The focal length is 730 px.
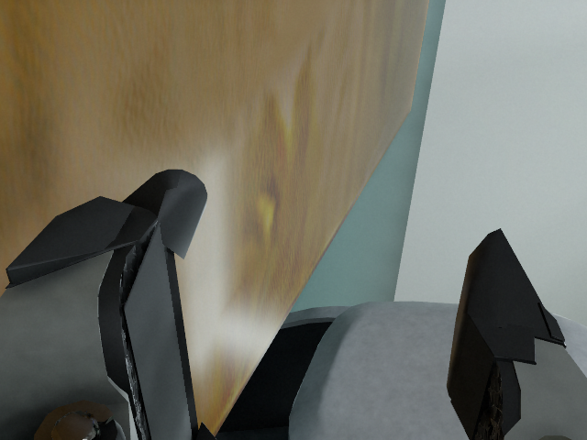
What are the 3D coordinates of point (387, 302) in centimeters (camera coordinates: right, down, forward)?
(6.5, 5.8, 50.8)

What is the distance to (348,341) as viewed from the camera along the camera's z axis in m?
0.472

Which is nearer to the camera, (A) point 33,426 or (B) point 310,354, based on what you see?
(A) point 33,426

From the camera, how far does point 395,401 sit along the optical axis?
429mm

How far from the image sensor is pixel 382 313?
0.490m

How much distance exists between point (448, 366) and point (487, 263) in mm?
332

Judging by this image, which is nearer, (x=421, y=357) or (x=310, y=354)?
(x=421, y=357)

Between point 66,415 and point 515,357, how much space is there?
0.064m

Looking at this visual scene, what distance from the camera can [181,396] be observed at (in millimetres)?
122

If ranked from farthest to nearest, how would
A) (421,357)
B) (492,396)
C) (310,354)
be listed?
(310,354) → (421,357) → (492,396)

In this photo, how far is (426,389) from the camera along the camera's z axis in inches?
16.93

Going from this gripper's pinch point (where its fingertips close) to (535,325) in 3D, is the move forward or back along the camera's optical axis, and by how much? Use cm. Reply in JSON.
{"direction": "back", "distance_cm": 2.4}

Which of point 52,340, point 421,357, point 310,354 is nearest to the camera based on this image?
point 52,340

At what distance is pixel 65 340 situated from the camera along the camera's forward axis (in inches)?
3.43

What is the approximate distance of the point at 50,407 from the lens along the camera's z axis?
8.9 cm

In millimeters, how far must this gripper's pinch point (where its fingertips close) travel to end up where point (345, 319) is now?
367

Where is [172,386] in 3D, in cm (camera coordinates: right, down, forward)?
(-1.9, 2.6, 11.6)

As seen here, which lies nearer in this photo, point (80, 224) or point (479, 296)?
point (80, 224)

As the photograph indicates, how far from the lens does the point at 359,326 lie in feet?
1.581

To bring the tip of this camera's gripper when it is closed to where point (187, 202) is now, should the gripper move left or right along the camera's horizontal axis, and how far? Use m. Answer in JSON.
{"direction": "left", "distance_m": 0.022}

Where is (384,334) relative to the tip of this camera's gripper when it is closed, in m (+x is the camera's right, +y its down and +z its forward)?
(0.052, 0.066, 0.335)

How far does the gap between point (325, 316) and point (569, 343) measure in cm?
20.7

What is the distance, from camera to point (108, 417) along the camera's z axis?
0.082 m

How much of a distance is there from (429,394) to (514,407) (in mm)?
337

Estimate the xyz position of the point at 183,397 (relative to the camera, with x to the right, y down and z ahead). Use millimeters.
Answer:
(-19, 30, 124)

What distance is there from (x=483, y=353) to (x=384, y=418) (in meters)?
0.326
